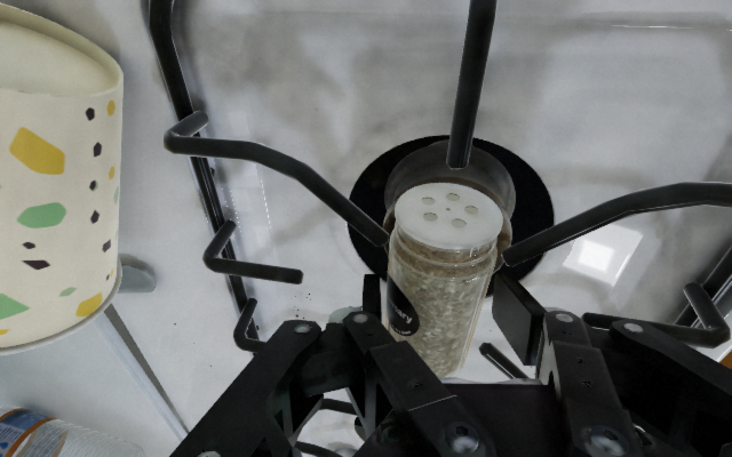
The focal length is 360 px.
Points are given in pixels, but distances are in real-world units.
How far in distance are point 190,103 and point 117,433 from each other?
0.394 m

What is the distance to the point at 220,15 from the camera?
141mm

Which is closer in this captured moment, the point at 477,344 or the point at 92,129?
the point at 92,129

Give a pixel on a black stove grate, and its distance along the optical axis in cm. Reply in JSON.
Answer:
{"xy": [183, 142], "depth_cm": 12.8}

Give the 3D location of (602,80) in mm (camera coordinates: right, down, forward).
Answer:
(87, -55, 135)

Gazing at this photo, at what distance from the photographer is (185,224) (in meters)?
0.190

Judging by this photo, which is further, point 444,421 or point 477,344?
point 477,344

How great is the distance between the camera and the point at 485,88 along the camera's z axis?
14.4 centimetres

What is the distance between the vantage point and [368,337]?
110 mm

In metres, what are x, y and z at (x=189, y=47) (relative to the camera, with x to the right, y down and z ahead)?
(-0.070, -0.072, 0.145)

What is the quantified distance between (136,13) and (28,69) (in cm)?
4.0

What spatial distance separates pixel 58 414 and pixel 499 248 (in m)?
0.473

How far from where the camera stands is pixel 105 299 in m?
0.180

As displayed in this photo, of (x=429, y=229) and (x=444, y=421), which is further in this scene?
(x=429, y=229)

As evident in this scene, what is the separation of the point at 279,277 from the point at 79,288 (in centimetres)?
8.6

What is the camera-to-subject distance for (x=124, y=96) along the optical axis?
0.500 ft

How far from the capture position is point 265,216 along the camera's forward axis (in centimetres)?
20.4

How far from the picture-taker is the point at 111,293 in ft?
0.604
